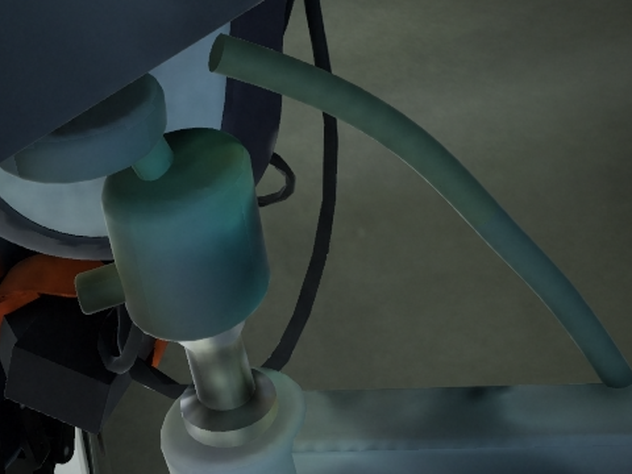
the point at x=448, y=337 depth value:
7.4 ft
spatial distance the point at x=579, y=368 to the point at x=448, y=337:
0.8 ft
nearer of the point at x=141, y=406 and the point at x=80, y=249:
the point at x=80, y=249
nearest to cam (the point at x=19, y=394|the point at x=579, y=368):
the point at x=19, y=394
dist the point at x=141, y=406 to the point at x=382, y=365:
1.3 ft
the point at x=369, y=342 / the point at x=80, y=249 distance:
6.3 ft
